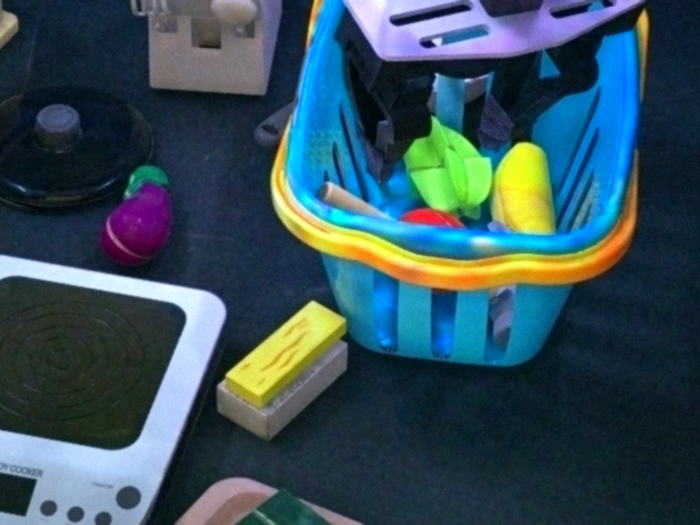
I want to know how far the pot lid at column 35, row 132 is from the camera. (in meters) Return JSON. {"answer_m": 1.36}
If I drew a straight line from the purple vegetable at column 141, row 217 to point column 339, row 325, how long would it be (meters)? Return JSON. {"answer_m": 0.14}
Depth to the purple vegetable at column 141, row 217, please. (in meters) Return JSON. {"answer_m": 1.27}
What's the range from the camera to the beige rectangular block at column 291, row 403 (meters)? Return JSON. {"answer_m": 1.19}
